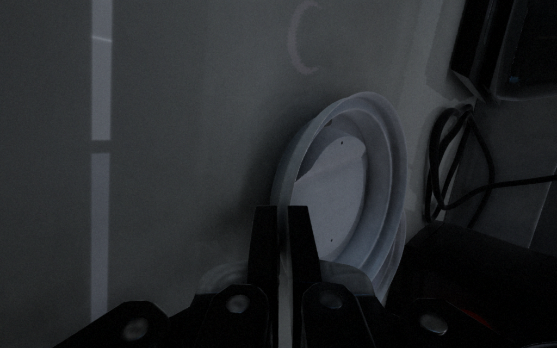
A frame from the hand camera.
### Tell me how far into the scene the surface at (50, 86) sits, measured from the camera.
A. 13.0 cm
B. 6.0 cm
B. 6.0 cm

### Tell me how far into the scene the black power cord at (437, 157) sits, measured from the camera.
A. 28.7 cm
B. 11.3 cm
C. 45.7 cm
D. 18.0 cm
A. 28.7 cm

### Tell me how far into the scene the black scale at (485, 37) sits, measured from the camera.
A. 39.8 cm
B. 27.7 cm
B. 27.7 cm

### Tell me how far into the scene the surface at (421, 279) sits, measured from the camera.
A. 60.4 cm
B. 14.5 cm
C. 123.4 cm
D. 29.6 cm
D. 29.6 cm

